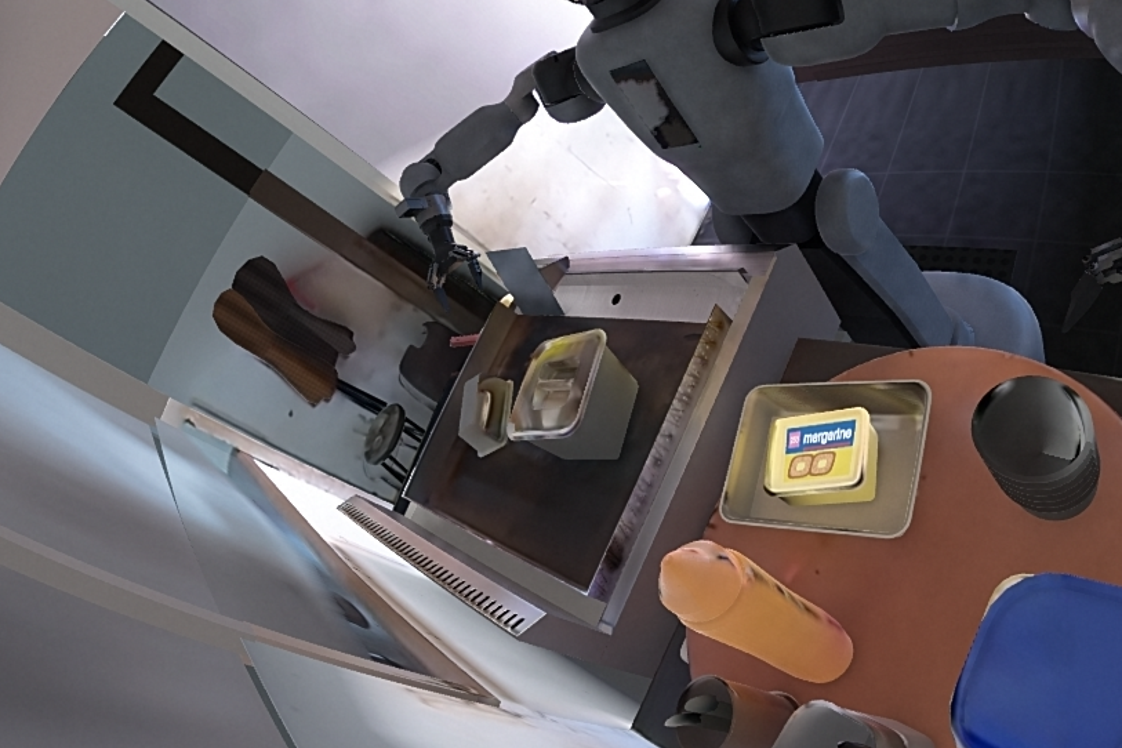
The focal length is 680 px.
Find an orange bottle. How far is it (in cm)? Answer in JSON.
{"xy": [783, 631], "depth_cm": 59.6}
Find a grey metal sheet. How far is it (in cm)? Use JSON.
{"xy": [536, 287], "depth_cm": 119.3}
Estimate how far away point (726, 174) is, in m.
0.93
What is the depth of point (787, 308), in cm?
95.9
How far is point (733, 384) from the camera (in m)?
0.90
